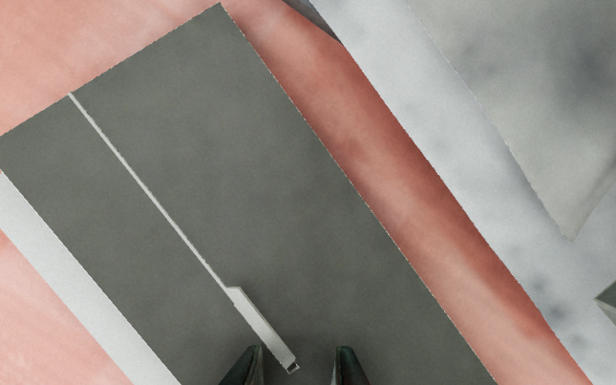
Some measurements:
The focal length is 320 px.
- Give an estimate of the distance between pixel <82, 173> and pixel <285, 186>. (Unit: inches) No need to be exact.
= 2
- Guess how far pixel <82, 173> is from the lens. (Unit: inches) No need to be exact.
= 3
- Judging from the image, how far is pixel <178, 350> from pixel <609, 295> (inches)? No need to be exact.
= 4
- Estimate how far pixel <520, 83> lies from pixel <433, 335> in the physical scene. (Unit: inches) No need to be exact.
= 3
